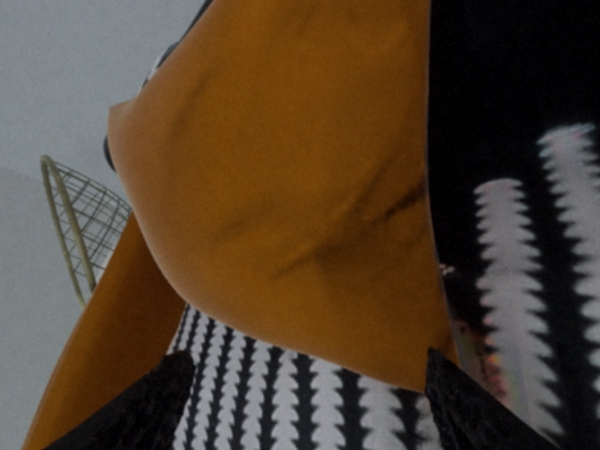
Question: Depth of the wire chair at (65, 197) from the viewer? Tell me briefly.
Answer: Around 60.6 centimeters.

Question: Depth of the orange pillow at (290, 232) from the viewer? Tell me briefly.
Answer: Around 17.6 centimeters.

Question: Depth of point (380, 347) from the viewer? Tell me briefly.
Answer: Around 18.1 centimeters.

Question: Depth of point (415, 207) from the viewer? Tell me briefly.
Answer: Around 17.0 centimeters.

